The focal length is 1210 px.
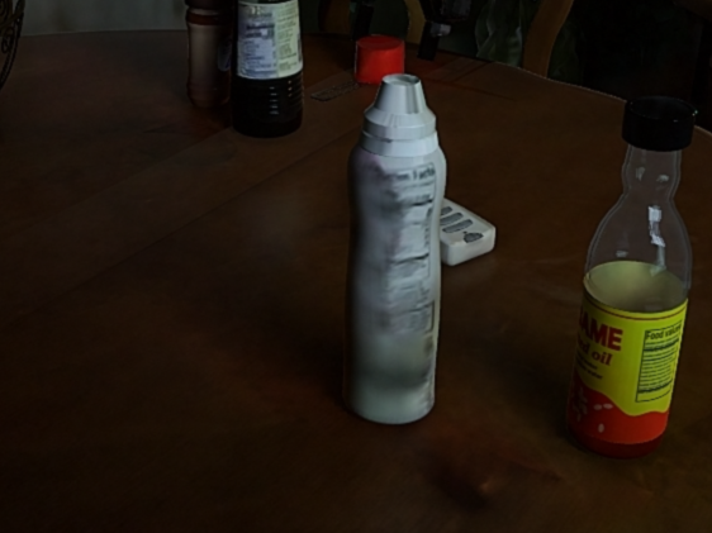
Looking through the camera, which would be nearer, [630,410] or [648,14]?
[630,410]

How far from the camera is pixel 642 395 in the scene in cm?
66.7

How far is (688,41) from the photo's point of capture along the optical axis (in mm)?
2013

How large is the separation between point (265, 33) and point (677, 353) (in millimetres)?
525

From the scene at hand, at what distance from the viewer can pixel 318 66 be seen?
1279 millimetres

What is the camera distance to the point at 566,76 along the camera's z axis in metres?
2.088

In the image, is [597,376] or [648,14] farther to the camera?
[648,14]

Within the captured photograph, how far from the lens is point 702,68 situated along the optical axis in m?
1.639

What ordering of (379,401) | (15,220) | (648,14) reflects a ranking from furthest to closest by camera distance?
(648,14) → (15,220) → (379,401)

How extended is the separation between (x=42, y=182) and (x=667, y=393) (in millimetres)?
568

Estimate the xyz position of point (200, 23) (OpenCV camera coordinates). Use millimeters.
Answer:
(-144, -226, 1123)

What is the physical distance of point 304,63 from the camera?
4.217ft

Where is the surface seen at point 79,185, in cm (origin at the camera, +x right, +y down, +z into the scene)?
(-23.2, -6.8, 100.9)

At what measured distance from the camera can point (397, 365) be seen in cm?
69.7

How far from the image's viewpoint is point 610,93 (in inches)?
81.53

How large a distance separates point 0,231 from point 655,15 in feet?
4.384

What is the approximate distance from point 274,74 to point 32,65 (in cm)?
34.0
